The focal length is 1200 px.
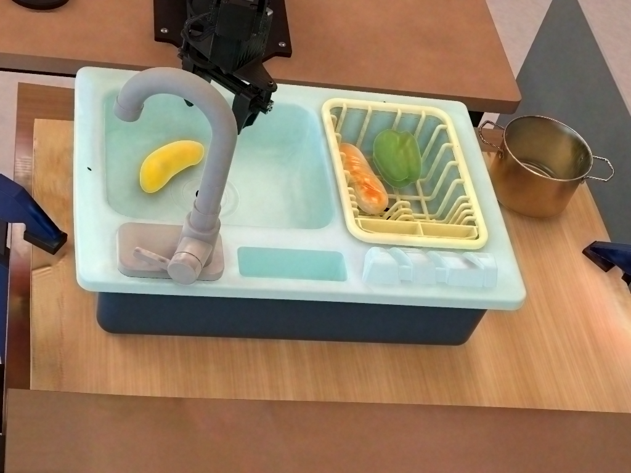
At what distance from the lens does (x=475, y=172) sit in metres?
1.15

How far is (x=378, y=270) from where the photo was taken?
101.4 cm

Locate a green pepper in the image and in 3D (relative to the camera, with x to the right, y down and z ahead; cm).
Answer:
[394, 167], at (7.5, -6.6, 114.6)

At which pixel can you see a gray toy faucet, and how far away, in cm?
[198, 222], 93.8 cm

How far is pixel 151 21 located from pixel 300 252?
0.46 meters

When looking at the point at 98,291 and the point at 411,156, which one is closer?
the point at 98,291

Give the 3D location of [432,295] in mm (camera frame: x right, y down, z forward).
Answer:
(100, 50, 1025)

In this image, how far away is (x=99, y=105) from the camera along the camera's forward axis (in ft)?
3.57

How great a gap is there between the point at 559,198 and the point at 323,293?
13.50 inches

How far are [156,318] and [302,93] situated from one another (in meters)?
0.29

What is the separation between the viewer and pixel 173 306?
994mm

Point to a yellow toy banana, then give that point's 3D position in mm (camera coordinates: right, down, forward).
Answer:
(177, 157), at (-127, -73, 1108)

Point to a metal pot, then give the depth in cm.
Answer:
(543,149), 129.2 cm

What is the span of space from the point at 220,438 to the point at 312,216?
0.958 feet

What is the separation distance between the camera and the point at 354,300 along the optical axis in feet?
3.32

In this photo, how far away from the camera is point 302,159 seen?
1160 mm

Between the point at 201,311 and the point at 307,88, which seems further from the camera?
the point at 307,88

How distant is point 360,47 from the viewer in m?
1.43

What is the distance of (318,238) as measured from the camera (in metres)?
1.04

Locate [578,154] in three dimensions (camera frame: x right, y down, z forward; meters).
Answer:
(0.276, -0.087, 1.262)

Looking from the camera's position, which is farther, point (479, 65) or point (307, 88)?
point (479, 65)

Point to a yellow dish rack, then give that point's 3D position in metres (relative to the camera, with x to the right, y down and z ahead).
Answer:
(402, 230), at (0.079, -0.005, 1.081)
